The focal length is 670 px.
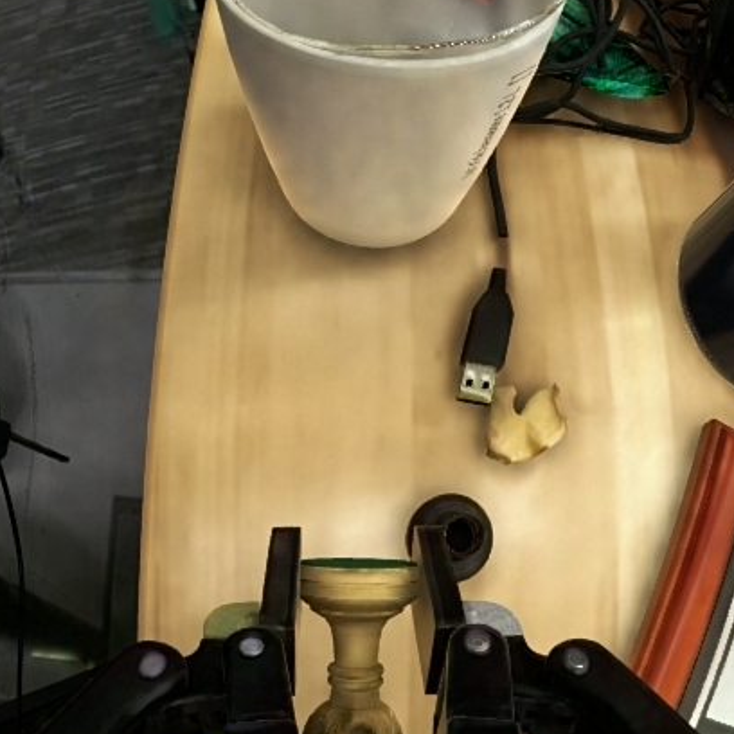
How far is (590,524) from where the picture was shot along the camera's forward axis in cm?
23.4

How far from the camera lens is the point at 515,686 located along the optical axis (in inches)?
4.41

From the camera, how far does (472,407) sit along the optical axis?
9.63 inches

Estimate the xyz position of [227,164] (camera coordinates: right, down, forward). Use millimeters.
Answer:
(-57, -87, 271)

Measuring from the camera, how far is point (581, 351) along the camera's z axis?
254 millimetres

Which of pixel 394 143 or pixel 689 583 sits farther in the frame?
pixel 689 583

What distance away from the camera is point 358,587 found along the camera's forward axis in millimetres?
137

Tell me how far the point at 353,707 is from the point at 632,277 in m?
0.21

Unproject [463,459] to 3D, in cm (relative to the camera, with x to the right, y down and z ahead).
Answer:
(3.5, 3.3, 23.9)

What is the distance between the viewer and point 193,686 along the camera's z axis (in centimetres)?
10.8

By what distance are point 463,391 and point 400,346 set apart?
0.097 feet

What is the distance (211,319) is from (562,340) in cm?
13.5

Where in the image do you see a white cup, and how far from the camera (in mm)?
(367, 38), 245 mm

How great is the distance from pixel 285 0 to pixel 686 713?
0.29 metres

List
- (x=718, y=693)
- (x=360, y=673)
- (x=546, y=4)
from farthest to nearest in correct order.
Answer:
(x=718, y=693), (x=546, y=4), (x=360, y=673)

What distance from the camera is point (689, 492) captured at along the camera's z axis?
23.2cm

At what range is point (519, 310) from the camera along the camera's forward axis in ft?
0.84
